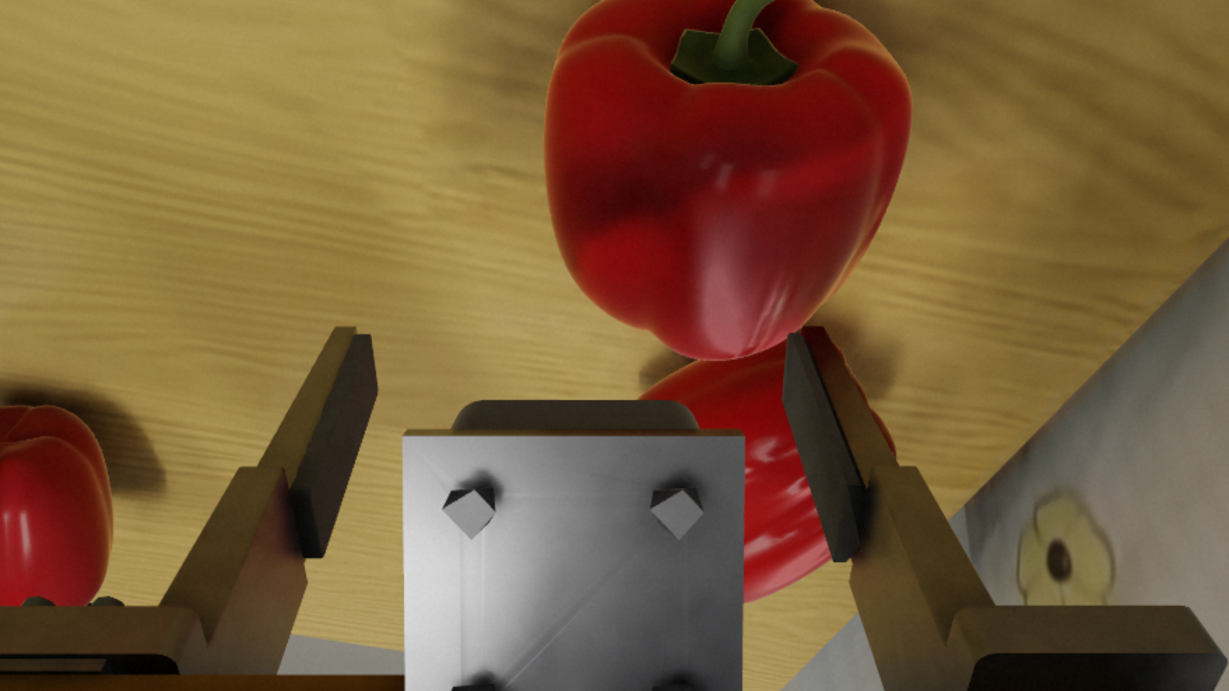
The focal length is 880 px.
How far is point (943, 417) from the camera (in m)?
0.326
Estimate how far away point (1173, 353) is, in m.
0.275
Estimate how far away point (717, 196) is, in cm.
16.1
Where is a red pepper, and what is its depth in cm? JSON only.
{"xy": [716, 193], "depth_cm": 16.1}
